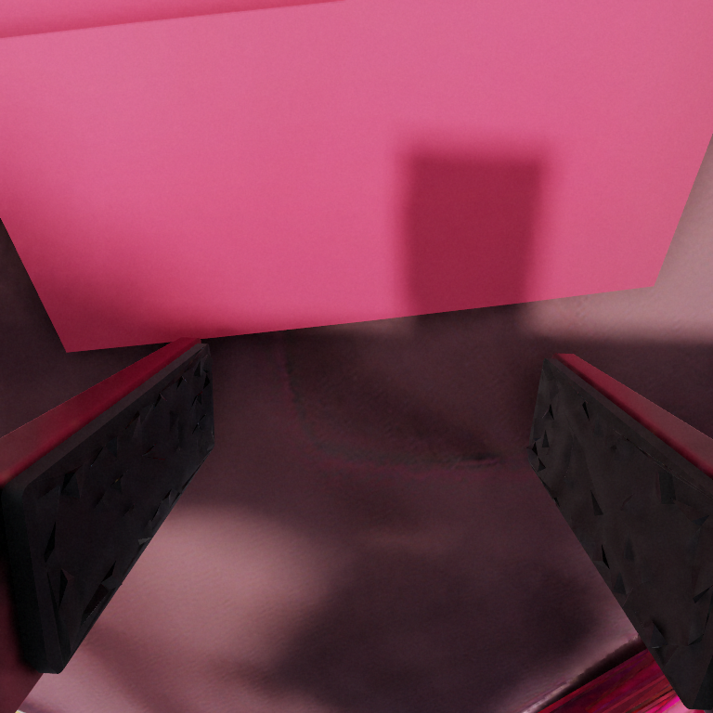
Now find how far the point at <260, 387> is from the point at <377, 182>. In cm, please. 5.7
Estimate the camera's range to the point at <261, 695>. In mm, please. 168
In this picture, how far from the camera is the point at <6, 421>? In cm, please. 11.8
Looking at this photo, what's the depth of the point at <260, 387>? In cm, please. 11.8
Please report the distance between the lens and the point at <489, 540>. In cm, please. 14.4
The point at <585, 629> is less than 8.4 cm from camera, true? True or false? False.
